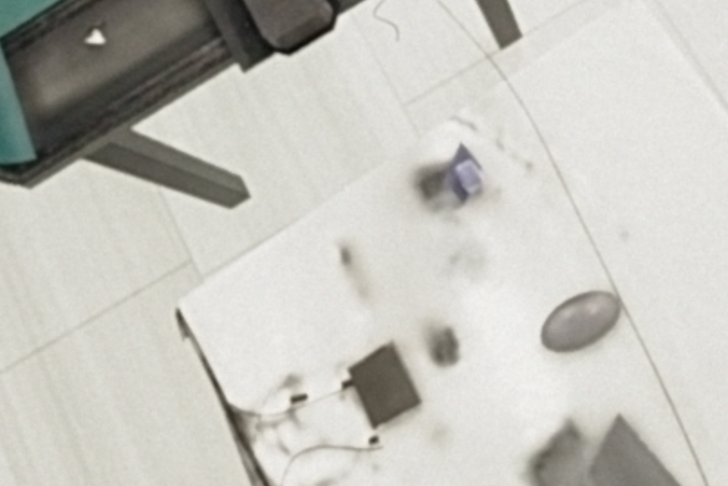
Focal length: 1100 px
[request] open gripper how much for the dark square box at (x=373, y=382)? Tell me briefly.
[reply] About 0.07 m across.
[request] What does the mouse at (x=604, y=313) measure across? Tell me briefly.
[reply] About 0.06 m across.
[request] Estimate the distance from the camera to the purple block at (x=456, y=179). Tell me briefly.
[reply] 1.31 m or so.
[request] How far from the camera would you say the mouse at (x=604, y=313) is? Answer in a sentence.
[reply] It's roughly 1.21 m from the lens.
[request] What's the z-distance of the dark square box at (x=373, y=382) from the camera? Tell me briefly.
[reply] Maybe 1.27 m.
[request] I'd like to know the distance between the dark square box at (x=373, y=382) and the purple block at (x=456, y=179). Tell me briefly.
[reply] Just about 0.25 m.
